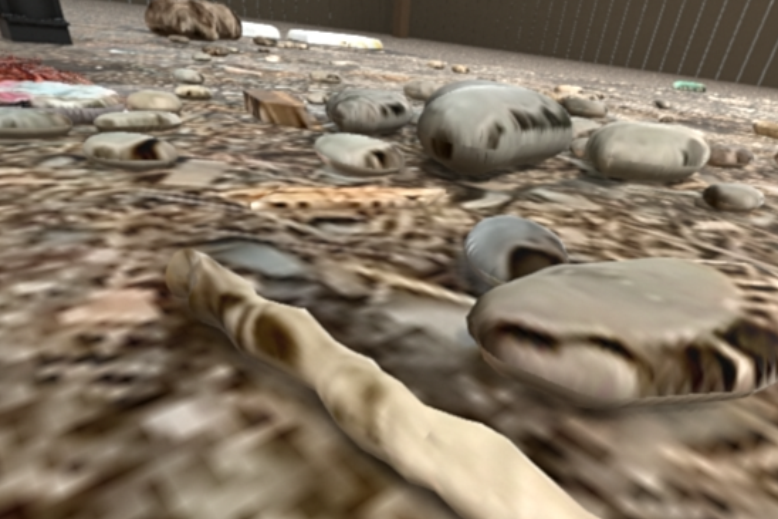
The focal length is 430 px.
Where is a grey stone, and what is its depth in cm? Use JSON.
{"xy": [687, 148], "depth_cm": 26.3}
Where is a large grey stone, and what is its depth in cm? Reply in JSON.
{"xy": [508, 125], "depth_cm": 21.9}
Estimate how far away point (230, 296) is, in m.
0.10
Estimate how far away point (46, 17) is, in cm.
53.9
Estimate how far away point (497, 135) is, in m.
0.21
